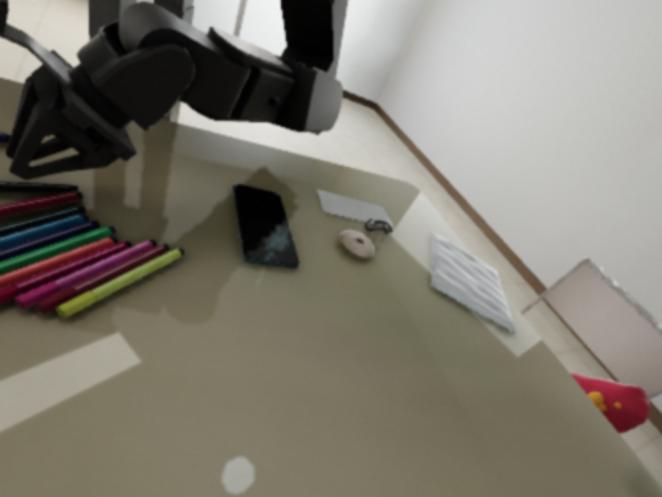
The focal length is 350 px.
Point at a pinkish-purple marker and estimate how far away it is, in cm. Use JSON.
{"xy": [73, 278], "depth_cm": 30.1}
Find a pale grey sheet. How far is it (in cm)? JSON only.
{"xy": [464, 278], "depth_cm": 61.6}
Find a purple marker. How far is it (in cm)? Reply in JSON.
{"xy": [62, 237], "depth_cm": 32.6}
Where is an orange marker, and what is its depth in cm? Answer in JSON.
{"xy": [43, 267], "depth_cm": 29.7}
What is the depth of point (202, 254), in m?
0.399
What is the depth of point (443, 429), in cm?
37.8
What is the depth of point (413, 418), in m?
0.371
